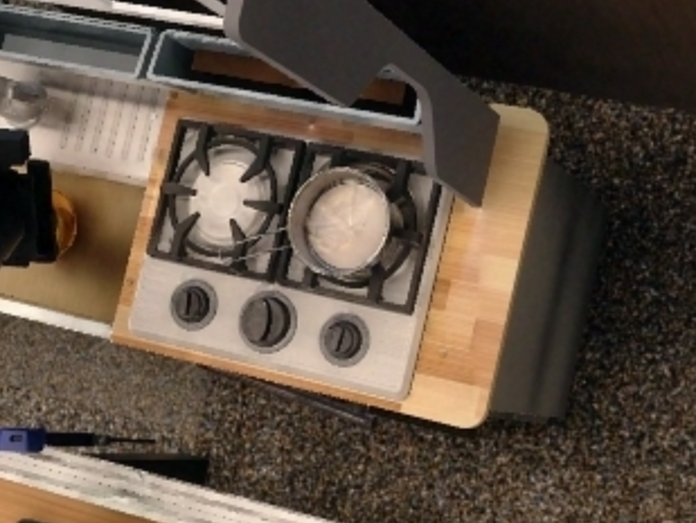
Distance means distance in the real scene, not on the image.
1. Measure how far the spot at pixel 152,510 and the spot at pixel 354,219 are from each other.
34 cm
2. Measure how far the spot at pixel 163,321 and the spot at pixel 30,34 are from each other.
31 cm
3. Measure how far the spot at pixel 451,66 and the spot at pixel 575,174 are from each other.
21 cm
